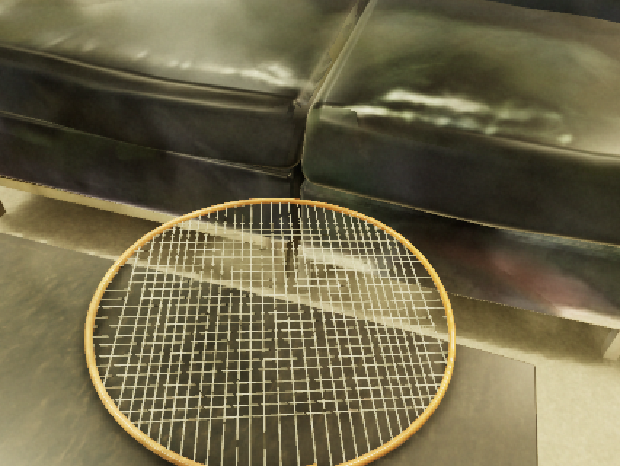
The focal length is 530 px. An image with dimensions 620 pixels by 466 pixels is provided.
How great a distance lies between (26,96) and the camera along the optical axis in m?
0.850

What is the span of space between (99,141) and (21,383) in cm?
55.0

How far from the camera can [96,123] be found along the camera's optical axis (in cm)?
83.5

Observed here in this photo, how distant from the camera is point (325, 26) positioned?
919 millimetres

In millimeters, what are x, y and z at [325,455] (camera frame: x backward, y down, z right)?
(-347, 148, 11)

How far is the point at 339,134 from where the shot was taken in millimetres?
729

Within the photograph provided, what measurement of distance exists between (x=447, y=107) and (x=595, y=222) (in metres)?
0.253

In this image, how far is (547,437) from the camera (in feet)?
2.511

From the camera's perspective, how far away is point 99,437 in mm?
352

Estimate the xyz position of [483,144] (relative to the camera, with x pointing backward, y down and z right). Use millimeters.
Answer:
(-684, -114, 229)

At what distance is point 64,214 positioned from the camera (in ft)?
3.632

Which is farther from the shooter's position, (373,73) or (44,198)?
(44,198)

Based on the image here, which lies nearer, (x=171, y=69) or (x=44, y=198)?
(x=171, y=69)

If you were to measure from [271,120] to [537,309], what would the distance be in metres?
0.511

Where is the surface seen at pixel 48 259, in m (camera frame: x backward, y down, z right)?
(-0.472, 0.024, -0.222)

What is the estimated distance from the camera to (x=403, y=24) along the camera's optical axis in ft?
3.064

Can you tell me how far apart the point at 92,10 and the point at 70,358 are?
711 millimetres

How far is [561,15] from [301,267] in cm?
69.2

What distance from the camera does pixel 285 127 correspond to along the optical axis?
754 millimetres

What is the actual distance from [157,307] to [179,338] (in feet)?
0.123
